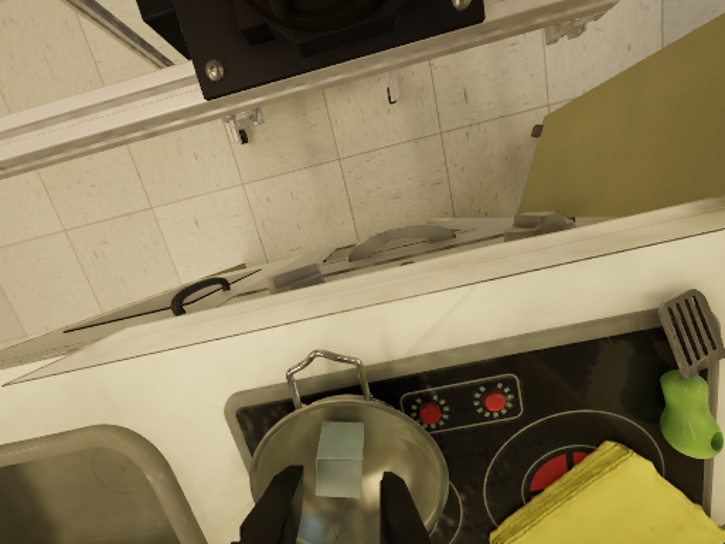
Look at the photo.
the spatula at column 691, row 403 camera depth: 12.7 cm
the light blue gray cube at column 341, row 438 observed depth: 13.8 cm
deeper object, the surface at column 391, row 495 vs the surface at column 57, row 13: the surface at column 57, row 13
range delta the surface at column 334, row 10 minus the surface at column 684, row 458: -4.9 cm
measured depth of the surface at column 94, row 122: 13.4 cm
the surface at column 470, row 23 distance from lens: 11.9 cm
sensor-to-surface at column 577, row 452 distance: 15.3 cm
